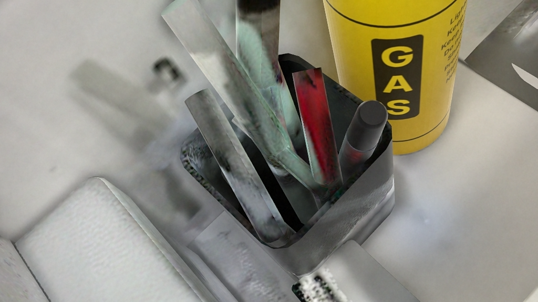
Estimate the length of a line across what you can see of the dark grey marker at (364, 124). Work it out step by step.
Physical size ≈ 1.2 cm
Edge pixels: (352, 119), (382, 131)
Size in the image = sqrt((382 - 352)^2 + (131 - 119)^2) = 32 px
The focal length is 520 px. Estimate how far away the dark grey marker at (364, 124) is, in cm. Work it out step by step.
Distance from the camera = focal length * physical size / size in the image = 520 * 1.2 / 32 = 19.5 cm
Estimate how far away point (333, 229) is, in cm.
24.5
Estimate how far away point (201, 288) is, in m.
0.203
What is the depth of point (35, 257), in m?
0.211
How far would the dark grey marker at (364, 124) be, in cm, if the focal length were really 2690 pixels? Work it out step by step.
Distance from the camera = focal length * physical size / size in the image = 2690 * 1.2 / 32 = 100.9 cm
